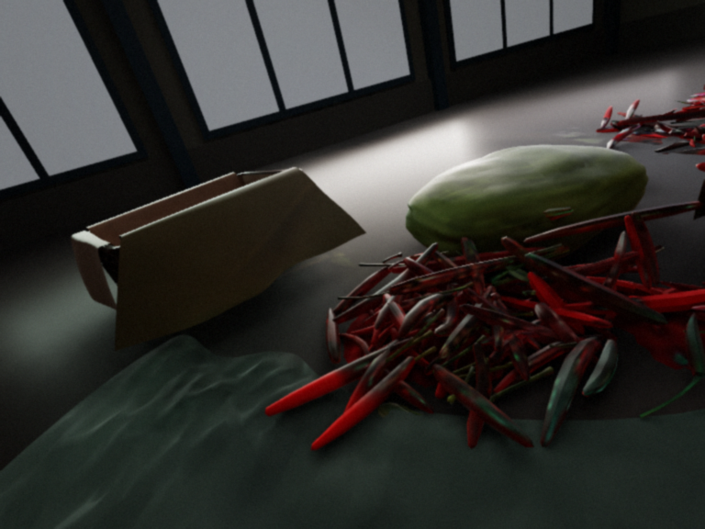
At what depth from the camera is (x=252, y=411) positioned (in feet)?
1.581

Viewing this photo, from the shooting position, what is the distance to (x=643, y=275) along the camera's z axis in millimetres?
458

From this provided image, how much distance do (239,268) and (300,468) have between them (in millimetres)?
384

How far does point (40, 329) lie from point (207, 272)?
625mm

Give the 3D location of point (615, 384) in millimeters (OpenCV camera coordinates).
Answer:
(287, 131, 396)

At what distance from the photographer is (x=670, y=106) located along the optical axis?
1.347m

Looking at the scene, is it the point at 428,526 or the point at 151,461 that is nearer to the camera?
the point at 428,526

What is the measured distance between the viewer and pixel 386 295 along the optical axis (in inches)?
22.46

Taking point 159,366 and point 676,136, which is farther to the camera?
point 676,136

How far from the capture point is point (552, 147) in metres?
0.746

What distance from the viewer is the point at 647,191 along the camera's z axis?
0.786m

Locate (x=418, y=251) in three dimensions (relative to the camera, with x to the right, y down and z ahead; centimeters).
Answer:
(14.5, -2.9, 80.2)

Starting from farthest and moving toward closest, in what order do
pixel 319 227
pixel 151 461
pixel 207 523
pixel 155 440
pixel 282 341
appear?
pixel 319 227 → pixel 282 341 → pixel 155 440 → pixel 151 461 → pixel 207 523

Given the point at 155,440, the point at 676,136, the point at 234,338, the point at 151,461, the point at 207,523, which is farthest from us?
the point at 676,136

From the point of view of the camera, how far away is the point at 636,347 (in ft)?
1.419

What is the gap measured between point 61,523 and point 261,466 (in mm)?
228

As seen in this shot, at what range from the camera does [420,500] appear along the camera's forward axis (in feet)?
1.093

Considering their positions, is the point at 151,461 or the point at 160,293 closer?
the point at 151,461

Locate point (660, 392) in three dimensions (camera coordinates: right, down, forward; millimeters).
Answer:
(318, 132, 376)

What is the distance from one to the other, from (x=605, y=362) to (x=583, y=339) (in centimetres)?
4.1

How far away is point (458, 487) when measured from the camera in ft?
1.106

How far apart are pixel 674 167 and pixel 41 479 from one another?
1330 millimetres

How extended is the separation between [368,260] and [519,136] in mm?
1097
